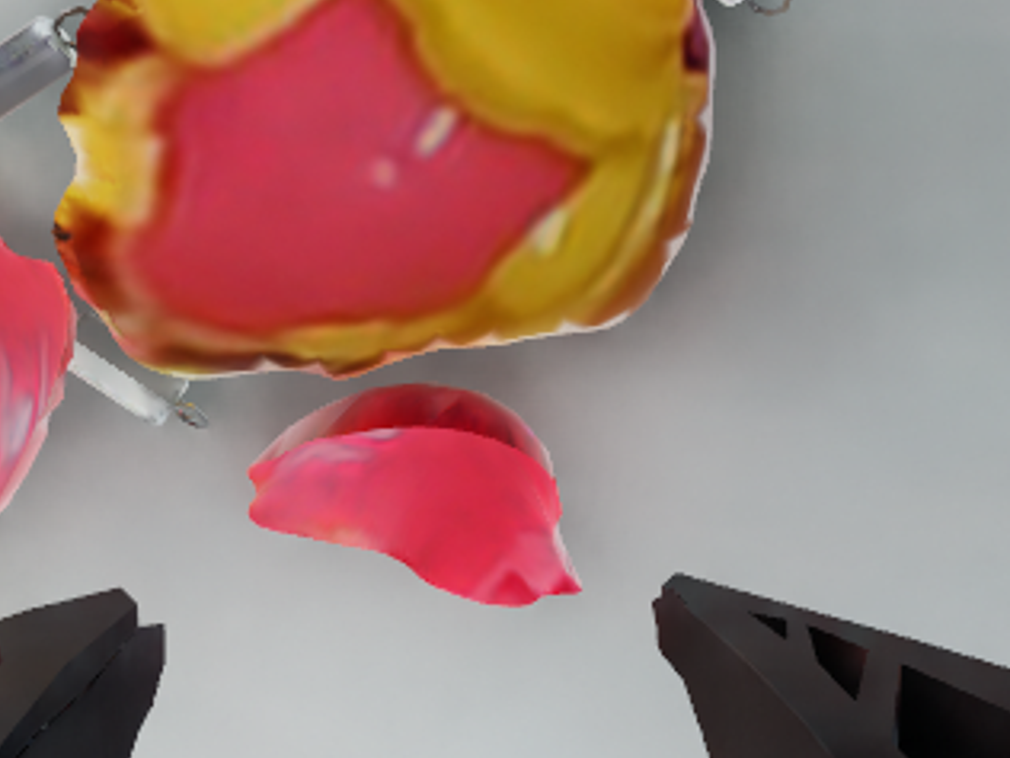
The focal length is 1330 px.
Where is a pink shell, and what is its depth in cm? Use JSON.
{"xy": [404, 497], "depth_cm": 16.8}
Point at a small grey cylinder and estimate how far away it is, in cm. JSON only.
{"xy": [17, 78], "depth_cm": 15.6}
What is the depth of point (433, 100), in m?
0.136
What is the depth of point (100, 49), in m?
0.145
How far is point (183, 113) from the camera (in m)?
0.139
